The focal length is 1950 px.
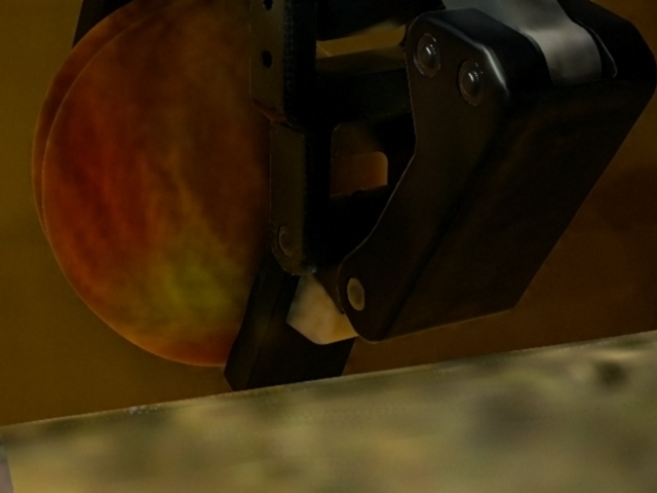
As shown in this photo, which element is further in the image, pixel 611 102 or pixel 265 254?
pixel 265 254

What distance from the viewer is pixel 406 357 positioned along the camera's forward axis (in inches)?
15.49

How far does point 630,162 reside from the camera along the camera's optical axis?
0.435 meters

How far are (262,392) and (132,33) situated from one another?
16.3 cm

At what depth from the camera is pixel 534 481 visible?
17.2 cm

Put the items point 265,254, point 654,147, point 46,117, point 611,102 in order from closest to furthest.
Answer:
point 611,102, point 265,254, point 46,117, point 654,147

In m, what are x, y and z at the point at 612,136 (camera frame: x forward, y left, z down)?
(0.272, -0.040, -0.015)

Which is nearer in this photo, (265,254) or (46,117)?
(265,254)

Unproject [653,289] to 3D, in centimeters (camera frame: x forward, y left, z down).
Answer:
(41.1, -6.8, 0.9)

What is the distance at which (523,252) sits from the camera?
28.9cm

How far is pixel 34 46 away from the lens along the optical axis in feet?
1.464

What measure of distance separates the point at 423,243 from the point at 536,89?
0.032m

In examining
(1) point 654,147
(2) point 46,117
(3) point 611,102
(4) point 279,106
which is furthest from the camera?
(1) point 654,147

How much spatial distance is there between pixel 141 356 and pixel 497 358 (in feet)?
0.689

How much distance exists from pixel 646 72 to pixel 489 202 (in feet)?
0.091

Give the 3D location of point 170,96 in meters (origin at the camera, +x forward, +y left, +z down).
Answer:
(0.323, 0.026, -0.025)

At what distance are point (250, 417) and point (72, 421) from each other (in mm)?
16

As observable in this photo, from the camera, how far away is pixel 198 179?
0.320m

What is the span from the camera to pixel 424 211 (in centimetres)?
27.4

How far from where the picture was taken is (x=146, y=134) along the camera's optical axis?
32.2 cm

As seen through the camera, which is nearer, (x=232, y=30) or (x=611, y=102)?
(x=611, y=102)

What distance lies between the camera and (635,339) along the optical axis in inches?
7.42

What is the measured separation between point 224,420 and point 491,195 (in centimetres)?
10.2
